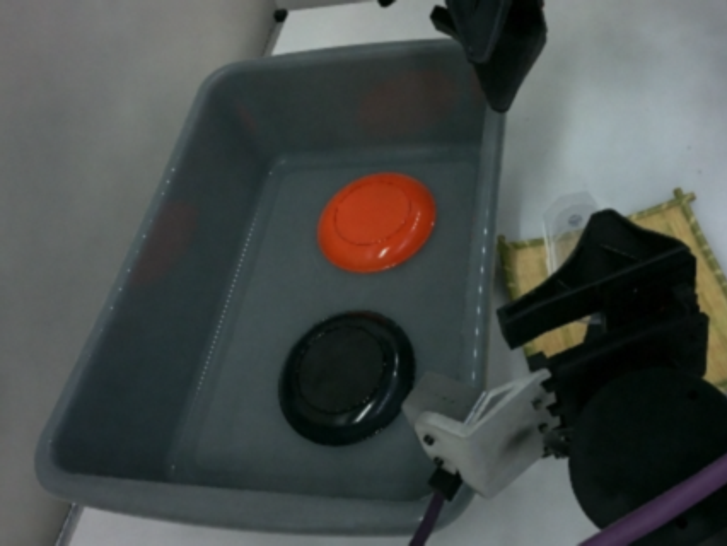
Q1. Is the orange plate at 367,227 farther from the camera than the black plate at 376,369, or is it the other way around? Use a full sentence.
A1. Of the orange plate at 367,227 and the black plate at 376,369, the one with the larger depth is the orange plate.

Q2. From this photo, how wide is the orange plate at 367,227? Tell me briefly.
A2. In reality, the orange plate at 367,227 is 153 millimeters wide.

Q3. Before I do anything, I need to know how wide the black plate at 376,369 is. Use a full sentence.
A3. The breadth of the black plate at 376,369 is about 151 millimeters.

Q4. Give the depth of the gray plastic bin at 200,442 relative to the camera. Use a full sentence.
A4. The range from the camera to the gray plastic bin at 200,442 is 604 millimeters.

